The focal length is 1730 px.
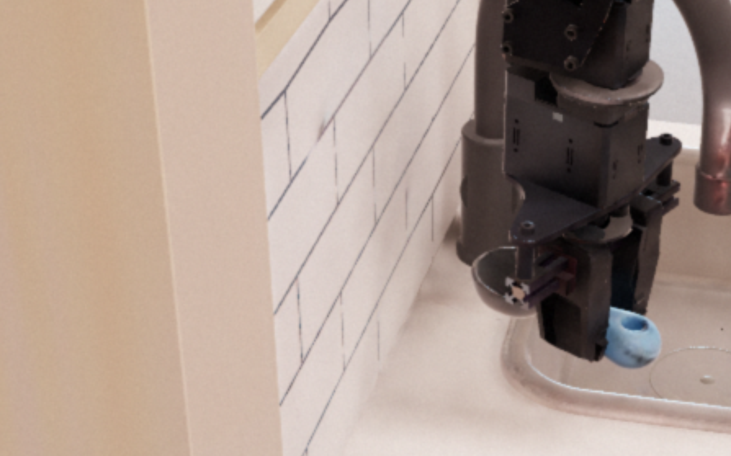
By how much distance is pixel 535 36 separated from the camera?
1.920 ft

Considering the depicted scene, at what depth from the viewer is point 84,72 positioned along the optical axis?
0.916ft

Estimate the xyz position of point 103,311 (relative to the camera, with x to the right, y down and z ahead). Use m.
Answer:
(-0.045, 0.014, 0.303)

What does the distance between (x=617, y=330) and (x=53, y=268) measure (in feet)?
1.198

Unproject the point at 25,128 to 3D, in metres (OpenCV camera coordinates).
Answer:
(-0.055, -0.016, 0.290)

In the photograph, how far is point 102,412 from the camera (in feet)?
1.033

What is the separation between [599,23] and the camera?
22.43 inches

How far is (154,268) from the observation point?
29.3 centimetres

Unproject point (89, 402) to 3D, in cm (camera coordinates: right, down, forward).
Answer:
(-4.9, 3.1, 31.5)

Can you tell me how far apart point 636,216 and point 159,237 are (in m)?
0.369

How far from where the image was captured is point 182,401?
305 mm

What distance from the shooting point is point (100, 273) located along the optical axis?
29.9 centimetres

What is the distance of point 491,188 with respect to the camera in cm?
79.8

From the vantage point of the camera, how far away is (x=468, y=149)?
795mm
